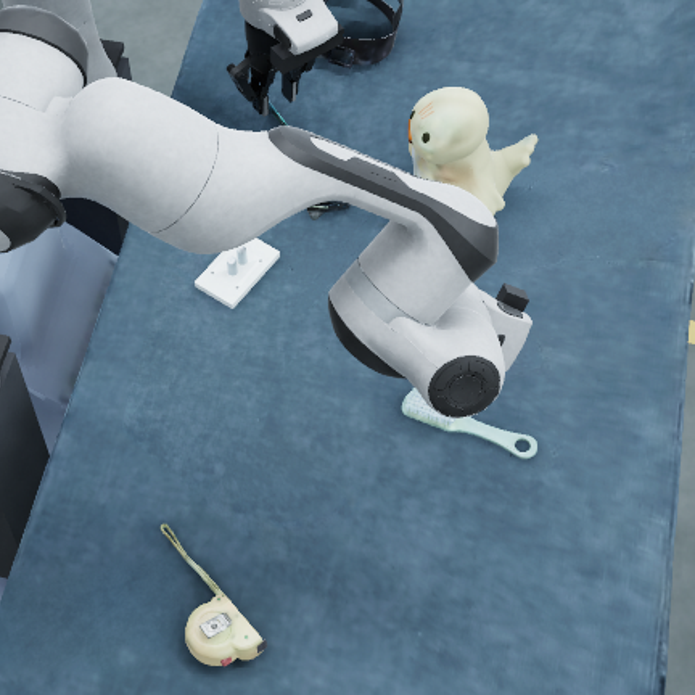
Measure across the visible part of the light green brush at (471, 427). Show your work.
Physical span ≈ 16.3 cm
Edges: (404, 399), (534, 453)
Span in pixels = sqrt((534 - 404)^2 + (453 - 399)^2) = 141 px
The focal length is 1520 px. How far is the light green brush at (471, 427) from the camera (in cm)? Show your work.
Depth = focal length * physical span / span in pixels = 1520 * 16.3 / 141 = 175.7 cm
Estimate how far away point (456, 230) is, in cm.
137.1
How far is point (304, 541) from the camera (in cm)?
172.1
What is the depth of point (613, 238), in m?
1.935
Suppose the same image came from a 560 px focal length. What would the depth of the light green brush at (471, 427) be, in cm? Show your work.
Depth = focal length * physical span / span in pixels = 560 * 16.3 / 141 = 64.7 cm
